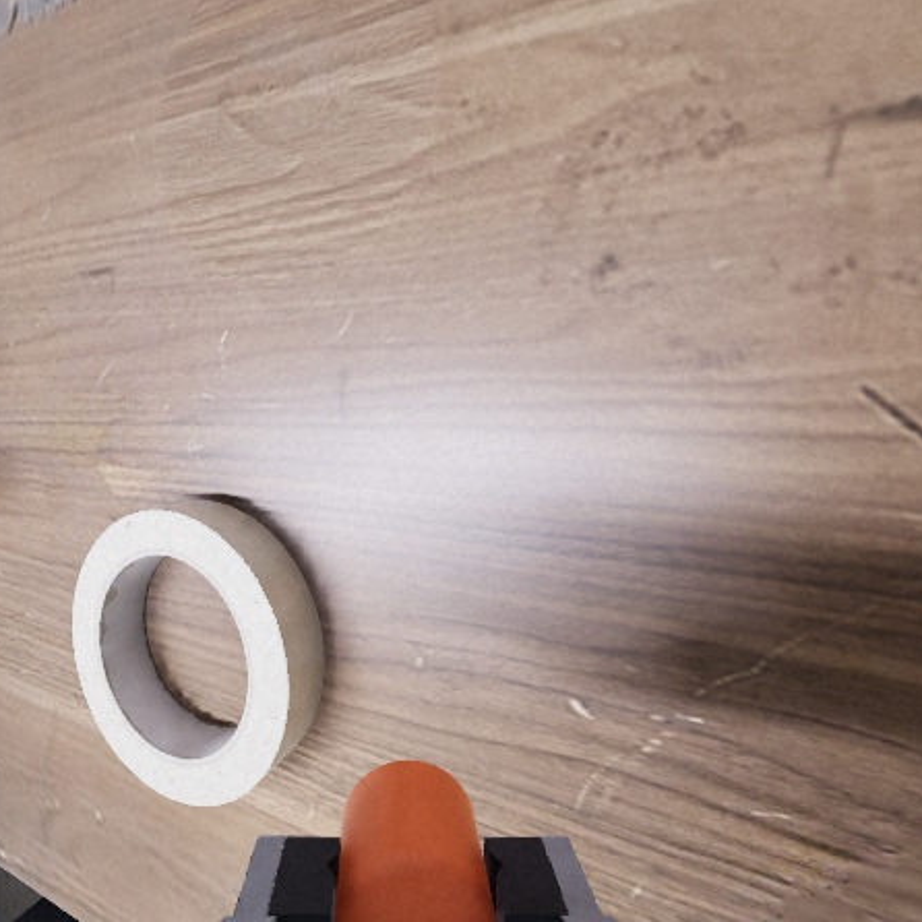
shift to point the jaws at the tape roll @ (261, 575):
49 mm left, then 24 mm up
TCP to the tape roll along tool axis:
95 mm
